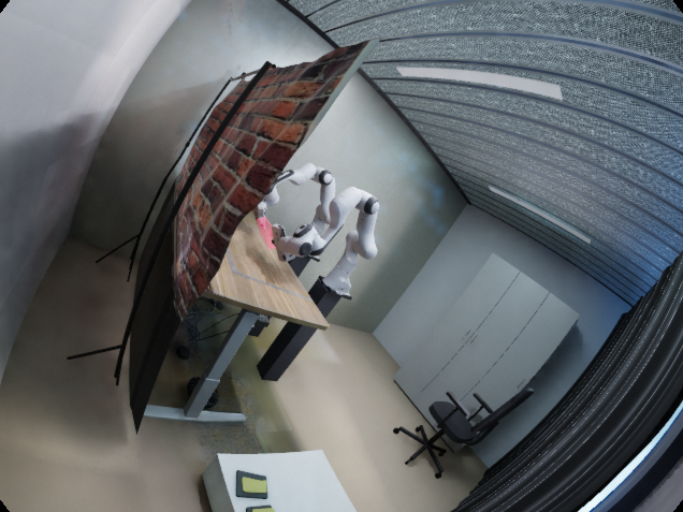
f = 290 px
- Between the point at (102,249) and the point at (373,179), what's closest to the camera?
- The point at (102,249).
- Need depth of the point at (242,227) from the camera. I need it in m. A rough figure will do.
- 1.8 m.
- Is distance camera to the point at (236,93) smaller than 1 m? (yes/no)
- No.
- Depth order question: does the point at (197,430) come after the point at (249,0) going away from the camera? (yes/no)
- No.
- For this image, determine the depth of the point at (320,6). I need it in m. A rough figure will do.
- 1.4 m.
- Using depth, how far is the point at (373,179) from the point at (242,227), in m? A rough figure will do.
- 1.6 m.
